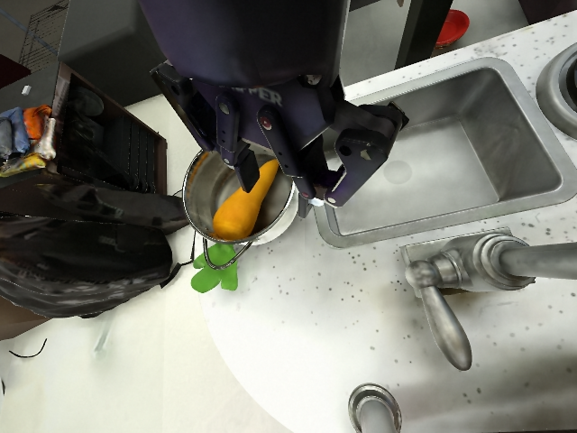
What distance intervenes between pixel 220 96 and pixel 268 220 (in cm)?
17.8

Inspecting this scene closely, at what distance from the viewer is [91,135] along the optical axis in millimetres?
820

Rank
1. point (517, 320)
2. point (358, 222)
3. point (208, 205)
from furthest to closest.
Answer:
point (358, 222) → point (208, 205) → point (517, 320)

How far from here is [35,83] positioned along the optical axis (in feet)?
2.317

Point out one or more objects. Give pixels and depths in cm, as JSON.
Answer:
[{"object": "tap lever", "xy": [425, 276], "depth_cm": 17.3}, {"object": "folded cloths", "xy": [22, 124], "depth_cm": 60.0}, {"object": "faucet", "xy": [524, 262], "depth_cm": 12.5}, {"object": "black backpack", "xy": [110, 208], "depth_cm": 72.4}]

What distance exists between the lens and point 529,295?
196 millimetres

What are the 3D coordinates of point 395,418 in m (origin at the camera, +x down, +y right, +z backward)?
(0.177, 0.094, -0.192)

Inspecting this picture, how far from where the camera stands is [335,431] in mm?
205

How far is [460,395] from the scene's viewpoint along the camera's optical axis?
0.626 ft

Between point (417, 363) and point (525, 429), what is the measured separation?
84 millimetres

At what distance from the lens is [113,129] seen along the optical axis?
921mm

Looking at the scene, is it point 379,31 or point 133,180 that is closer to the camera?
point 133,180

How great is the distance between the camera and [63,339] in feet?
3.241

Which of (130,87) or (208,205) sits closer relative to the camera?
(208,205)

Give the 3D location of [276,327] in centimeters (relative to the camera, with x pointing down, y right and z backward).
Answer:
(12.2, -1.3, -24.1)

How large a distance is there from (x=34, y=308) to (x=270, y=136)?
1.139 meters

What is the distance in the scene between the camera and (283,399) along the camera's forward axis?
222 millimetres

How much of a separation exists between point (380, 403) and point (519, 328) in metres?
0.139
